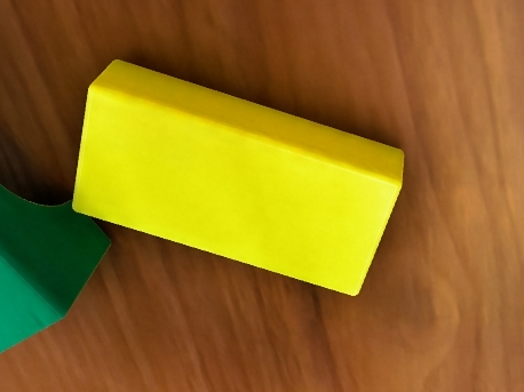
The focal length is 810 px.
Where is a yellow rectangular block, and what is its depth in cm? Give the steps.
Position in the image: (304, 205)
Opposite edges: (82, 131), (386, 223)
Apparent span = √((386 - 82)² + (223 - 131)²) = 318 px
Real span ≈ 6.0 cm
Distance = focal length × real span / apparent span = 810 × 6.0 / 318 = 15.3 cm
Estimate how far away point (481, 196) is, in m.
0.169
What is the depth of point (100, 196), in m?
0.159
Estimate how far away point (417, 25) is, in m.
0.151
